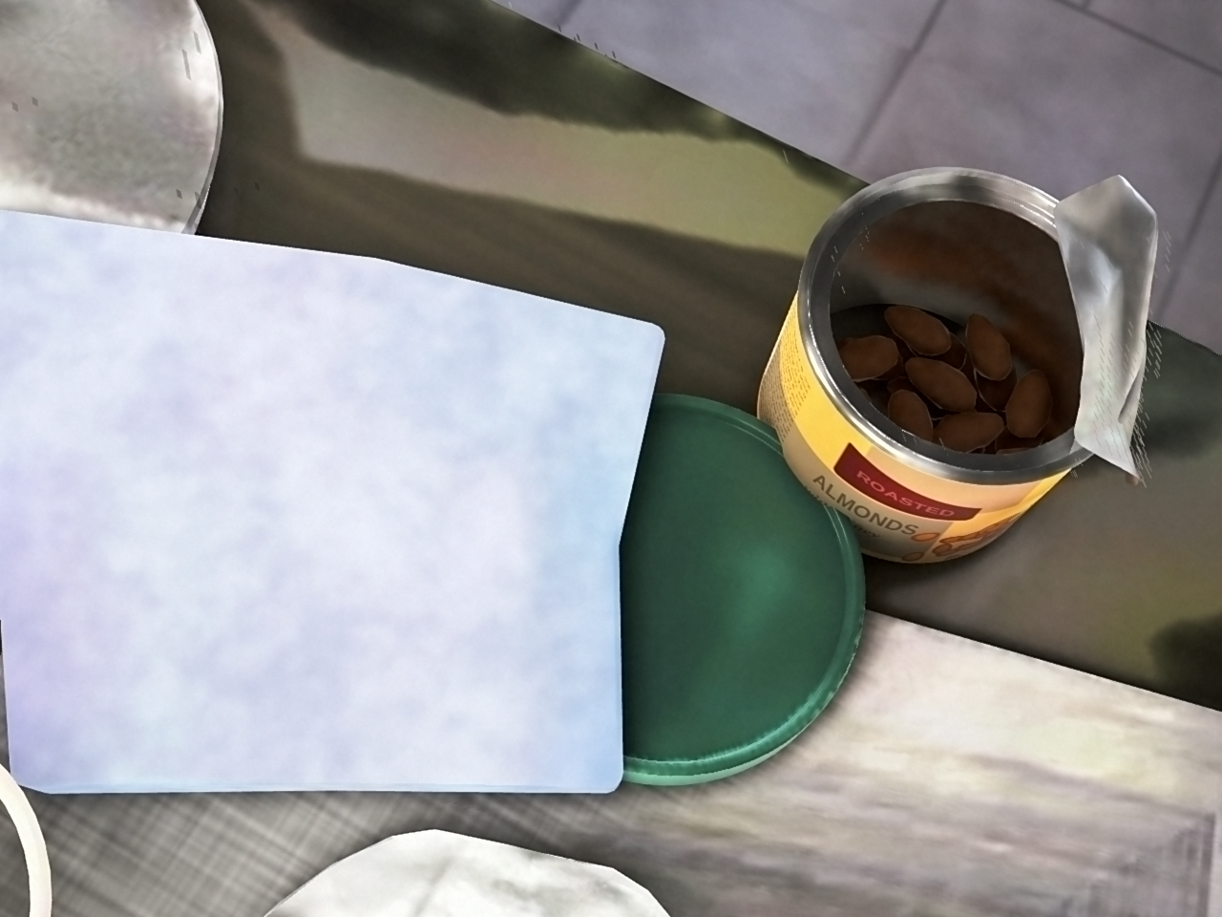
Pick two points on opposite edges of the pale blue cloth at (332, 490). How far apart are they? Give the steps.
Real size ≈ 13.8 cm
Endpoints: (332, 253), (332, 789)
Apparent size = 789 - 253 = 536 px
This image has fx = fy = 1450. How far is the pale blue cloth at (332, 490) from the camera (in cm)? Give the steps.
Distance from the camera = focal length * real size / apparent size = 1450 * 13.8 / 536 = 37.3 cm
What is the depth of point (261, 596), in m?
0.348
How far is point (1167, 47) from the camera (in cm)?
142.9
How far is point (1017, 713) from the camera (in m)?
0.373
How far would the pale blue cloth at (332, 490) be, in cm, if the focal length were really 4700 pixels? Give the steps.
Distance from the camera = focal length * real size / apparent size = 4700 * 13.8 / 536 = 121.0 cm
